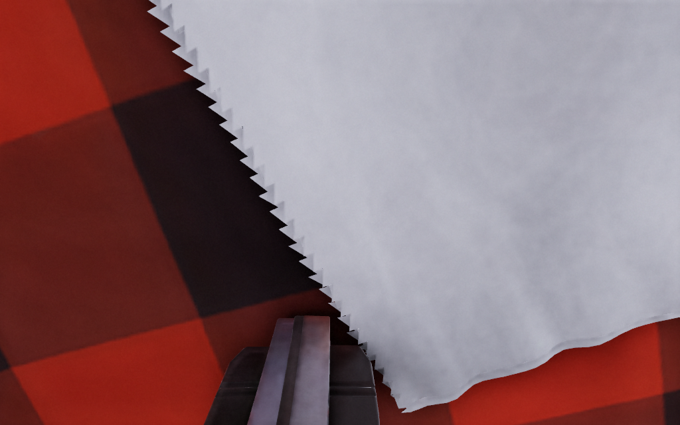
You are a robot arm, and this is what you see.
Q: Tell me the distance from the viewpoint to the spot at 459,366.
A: 8.8 cm
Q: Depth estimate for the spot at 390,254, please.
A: 8.0 cm
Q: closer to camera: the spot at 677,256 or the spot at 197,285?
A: The spot at 677,256
